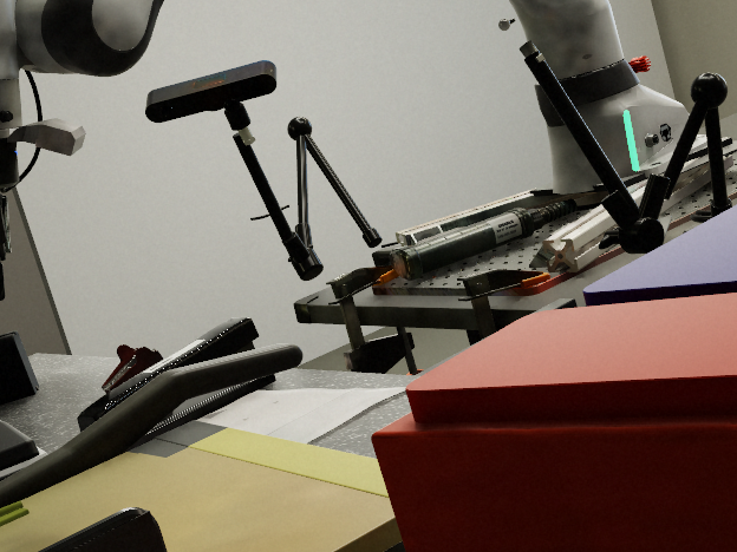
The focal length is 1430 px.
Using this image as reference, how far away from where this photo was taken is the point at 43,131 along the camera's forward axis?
51.93 inches

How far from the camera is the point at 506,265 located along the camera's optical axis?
1.685 m

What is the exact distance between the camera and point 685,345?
1.320ft

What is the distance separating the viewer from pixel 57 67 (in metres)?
1.365

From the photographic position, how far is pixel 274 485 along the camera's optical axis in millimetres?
718

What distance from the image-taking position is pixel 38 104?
148.8cm

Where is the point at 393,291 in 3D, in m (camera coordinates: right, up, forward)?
(0.031, -0.020, 1.746)

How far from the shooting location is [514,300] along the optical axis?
5.079 ft

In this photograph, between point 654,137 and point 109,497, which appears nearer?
point 109,497

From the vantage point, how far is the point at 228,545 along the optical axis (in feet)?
2.129

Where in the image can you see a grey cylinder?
[509, 224]

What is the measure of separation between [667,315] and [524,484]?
0.242 feet

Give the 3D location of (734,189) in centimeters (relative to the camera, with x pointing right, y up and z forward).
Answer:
(44.8, 10.6, 175.0)

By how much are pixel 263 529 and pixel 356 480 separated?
0.178ft

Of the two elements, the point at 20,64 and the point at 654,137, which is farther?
the point at 654,137

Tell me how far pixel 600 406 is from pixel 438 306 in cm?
123.1

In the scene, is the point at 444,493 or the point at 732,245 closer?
the point at 444,493

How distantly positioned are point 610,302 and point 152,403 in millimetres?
446
